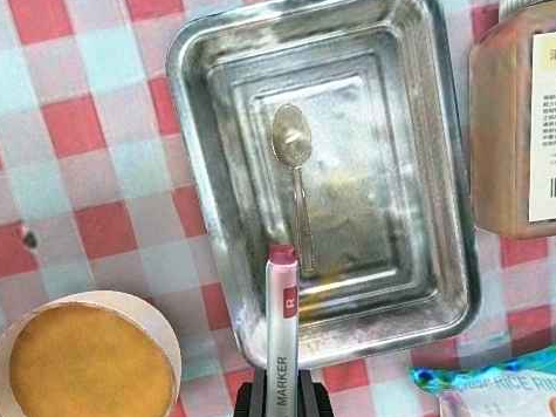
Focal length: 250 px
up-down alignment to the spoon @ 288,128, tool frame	up 14 cm
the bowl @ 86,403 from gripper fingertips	15 cm
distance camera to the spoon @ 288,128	19 cm
